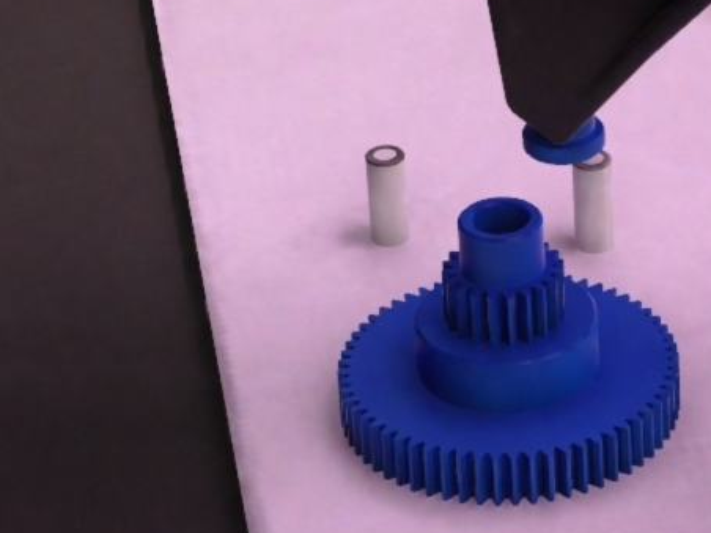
- the small blue gear at (480, 283) observed depth: 0.794 m
- depth reading for the spot at pixel (611, 381): 0.805 m
- measured distance the spot at pixel (19, 323) to the large blue round gear at (629, 392): 0.132 m
